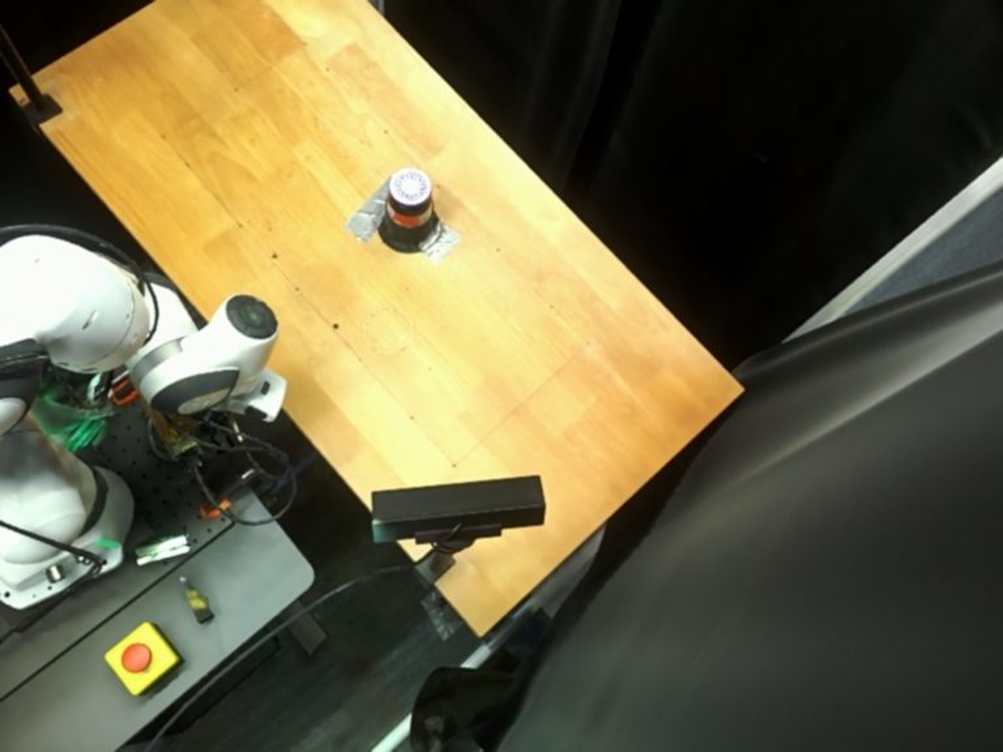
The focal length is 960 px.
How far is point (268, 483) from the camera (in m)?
1.536
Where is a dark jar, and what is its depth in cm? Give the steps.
Location: (396, 210)
Edges: (386, 207), (430, 210)
Apparent size = √((430 − 386)² + (210 − 207)²) = 44 px
True size ≈ 7.1 cm
Distance = focal length × true size / apparent size = 960 × 7.1 / 44 = 154.9 cm
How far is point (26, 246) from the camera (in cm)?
83.3
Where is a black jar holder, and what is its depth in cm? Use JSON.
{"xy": [409, 236], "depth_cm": 158.3}
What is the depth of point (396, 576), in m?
2.294
